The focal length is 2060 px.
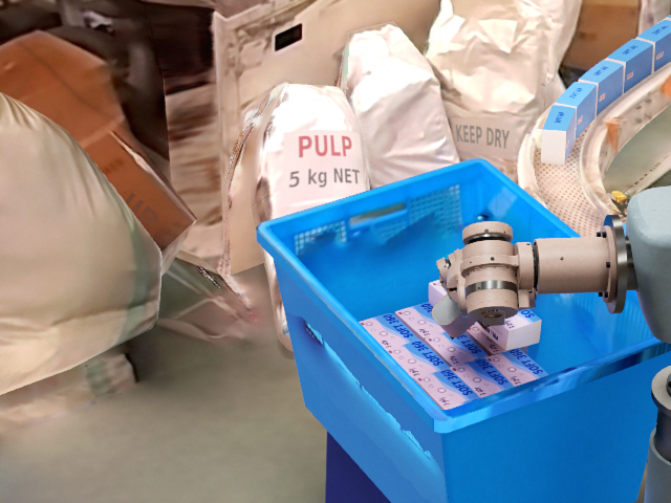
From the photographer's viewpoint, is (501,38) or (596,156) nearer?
(596,156)

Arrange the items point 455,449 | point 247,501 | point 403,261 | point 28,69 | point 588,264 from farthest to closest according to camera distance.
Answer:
point 28,69 → point 247,501 → point 403,261 → point 455,449 → point 588,264

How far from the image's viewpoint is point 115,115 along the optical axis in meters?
5.668

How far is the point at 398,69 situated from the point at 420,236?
1167 millimetres

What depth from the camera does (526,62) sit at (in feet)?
19.086

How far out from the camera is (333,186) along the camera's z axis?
17.279 ft

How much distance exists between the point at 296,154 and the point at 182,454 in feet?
2.721

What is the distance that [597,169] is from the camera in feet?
15.115

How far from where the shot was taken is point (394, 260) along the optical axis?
14.617 feet

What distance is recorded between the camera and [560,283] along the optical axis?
11.192 feet

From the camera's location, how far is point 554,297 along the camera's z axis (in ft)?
14.033

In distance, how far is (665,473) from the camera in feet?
11.846

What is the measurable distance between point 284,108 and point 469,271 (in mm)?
1998

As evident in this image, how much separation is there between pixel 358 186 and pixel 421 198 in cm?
92.1

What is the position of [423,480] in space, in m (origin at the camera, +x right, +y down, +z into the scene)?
(0.168, 0.439, 3.939)

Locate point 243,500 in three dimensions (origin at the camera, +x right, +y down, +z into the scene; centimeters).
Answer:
(-21.6, 58.7, 484.1)

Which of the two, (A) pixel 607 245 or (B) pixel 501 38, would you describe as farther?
(B) pixel 501 38

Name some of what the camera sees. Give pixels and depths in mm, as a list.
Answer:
- tissue pack (460,348): 4331 mm
